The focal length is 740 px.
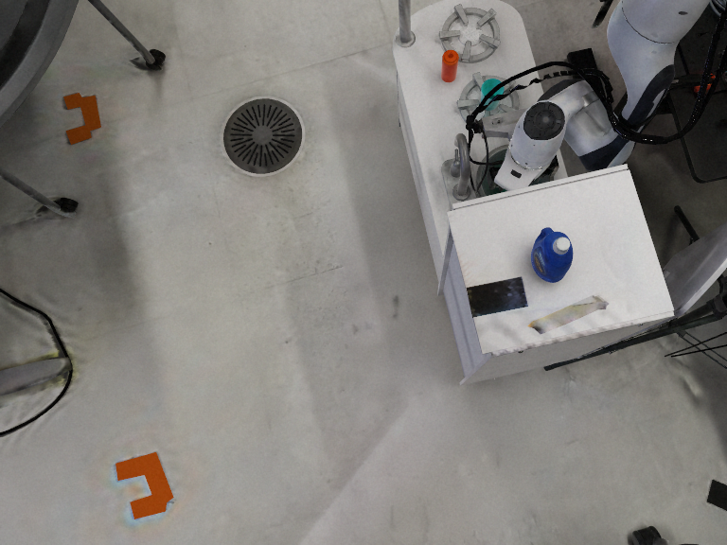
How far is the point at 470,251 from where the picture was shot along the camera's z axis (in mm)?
1195

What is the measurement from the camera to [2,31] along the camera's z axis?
161.8cm

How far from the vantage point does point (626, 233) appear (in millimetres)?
1184

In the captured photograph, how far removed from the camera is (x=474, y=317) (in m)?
1.173

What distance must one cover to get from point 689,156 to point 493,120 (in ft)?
1.216

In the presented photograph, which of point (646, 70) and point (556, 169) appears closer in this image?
point (646, 70)

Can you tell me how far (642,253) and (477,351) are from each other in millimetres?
399

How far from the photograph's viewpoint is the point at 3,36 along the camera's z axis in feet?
5.333

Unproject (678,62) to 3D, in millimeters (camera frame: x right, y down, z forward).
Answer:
(580, -386, 1368)

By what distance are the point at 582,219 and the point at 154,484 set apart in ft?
4.472

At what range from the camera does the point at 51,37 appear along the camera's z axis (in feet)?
5.726

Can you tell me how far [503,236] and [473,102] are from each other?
20.76 inches

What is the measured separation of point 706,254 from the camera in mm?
1284

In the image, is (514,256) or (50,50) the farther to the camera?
(50,50)

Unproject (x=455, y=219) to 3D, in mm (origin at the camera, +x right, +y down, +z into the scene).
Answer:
(150, -85, 1207)

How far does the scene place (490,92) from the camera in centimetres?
141.6

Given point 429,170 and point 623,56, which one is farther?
point 429,170
